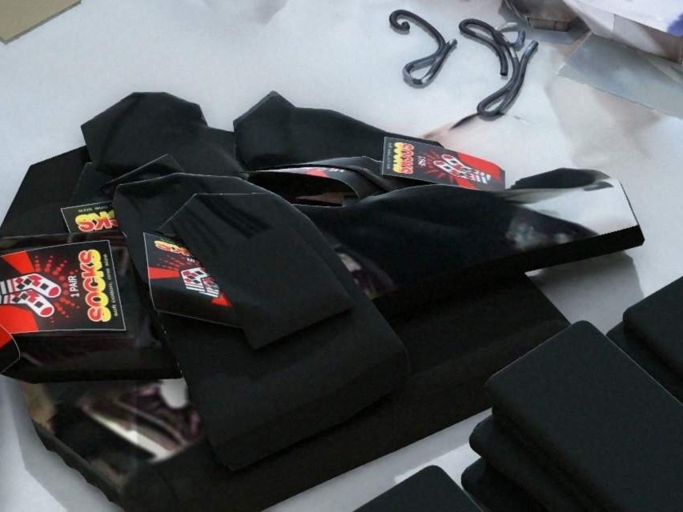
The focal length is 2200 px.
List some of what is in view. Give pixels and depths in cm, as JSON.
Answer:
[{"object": "sock hanger", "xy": [437, 55], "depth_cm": 149.0}, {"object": "black sock", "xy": [424, 248], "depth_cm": 128.9}, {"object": "black hooks", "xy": [501, 38], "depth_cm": 150.7}]

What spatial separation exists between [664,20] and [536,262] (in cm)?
24.9

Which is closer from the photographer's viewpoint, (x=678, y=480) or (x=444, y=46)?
(x=678, y=480)

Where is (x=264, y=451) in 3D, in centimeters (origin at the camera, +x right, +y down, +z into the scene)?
(-4.2, 10.8, 121.6)

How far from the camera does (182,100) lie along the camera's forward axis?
1.434m

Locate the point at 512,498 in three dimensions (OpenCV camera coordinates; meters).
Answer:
(0.095, 0.135, 1.223)

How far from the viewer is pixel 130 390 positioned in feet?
4.100

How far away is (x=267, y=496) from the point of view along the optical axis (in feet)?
4.047

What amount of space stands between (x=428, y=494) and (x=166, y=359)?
173 millimetres

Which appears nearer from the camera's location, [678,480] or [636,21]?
[678,480]

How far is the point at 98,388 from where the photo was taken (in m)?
1.250

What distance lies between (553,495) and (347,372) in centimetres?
13.7

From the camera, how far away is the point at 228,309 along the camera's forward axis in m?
1.224

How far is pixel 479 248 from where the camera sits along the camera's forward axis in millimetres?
1299

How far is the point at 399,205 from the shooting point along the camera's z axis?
1313 mm

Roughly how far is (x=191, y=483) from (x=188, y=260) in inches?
5.20

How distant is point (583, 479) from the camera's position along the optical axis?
1161 mm

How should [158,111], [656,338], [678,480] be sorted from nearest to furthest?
[678,480]
[656,338]
[158,111]
